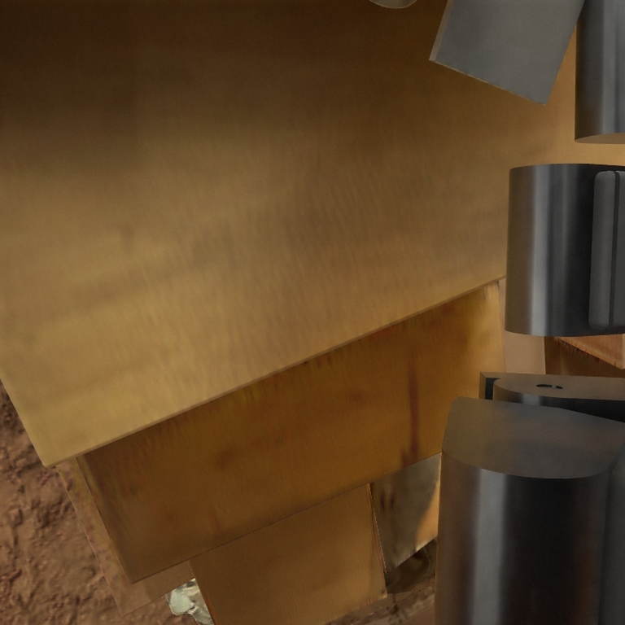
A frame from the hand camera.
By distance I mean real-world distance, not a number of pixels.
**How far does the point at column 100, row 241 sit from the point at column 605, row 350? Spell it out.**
sixty centimetres

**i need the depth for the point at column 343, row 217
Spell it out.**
seventeen centimetres

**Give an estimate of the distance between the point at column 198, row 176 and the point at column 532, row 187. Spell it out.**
nine centimetres

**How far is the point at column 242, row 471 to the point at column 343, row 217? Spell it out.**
thirteen centimetres

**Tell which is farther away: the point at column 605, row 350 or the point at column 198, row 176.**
the point at column 605, row 350

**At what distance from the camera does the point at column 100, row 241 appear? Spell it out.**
fifteen centimetres

